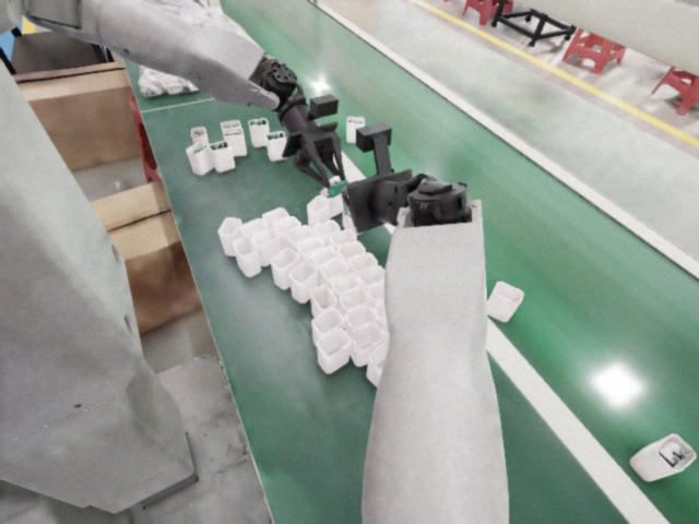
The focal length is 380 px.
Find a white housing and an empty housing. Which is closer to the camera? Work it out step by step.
White housing: at (674, 452), depth: about 44.4 cm
Empty housing: at (339, 352), depth: about 50.2 cm
Compare the depths: 44.4 < 50.2
Closer: white housing
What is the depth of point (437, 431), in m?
0.263
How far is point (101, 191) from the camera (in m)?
1.914
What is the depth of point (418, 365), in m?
0.298
